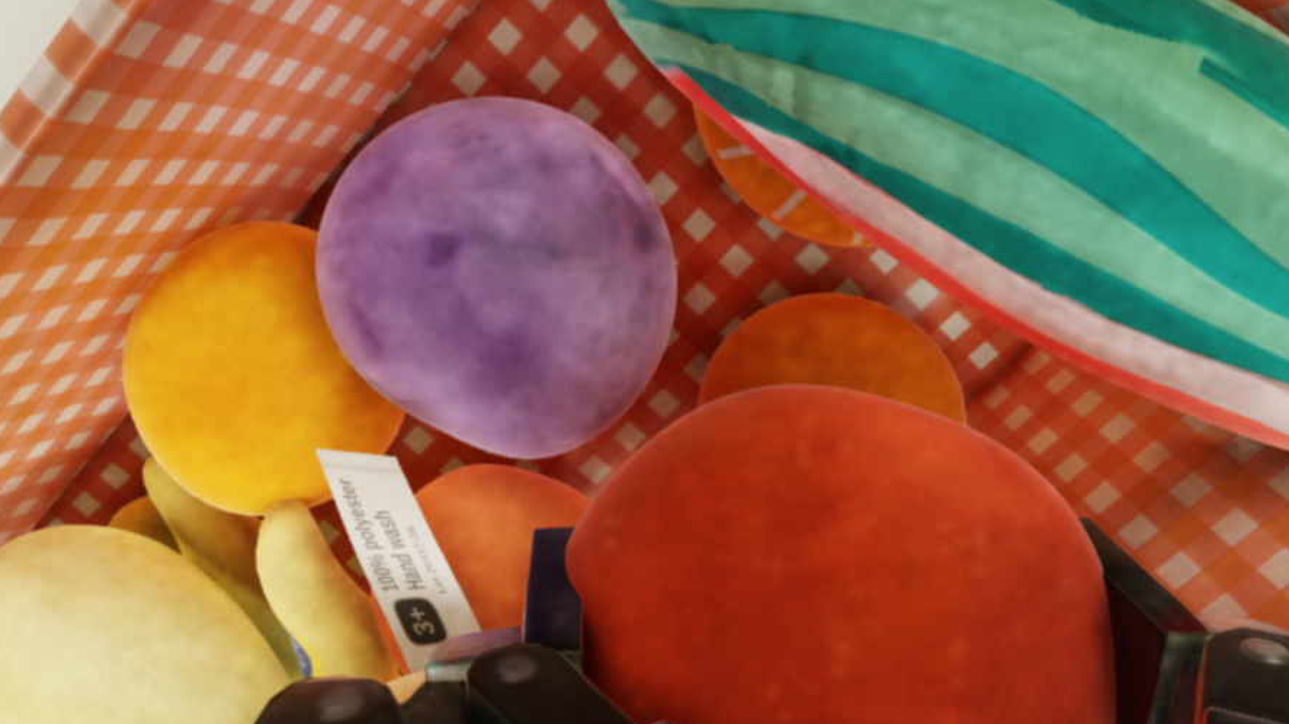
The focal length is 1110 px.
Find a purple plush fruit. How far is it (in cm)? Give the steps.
Location: (489, 230)
Endpoints: (335, 187), (663, 351)
Apparent size = √((663 − 335)² + (351 − 187)²) = 367 px
Physical size ≈ 5.6 cm
Depth = focal length × physical size ÷ apparent size = 1110 × 5.6 ÷ 367 = 16.9 cm
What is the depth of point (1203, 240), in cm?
12.0
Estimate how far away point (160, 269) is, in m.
0.20
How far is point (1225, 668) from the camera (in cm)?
11.7
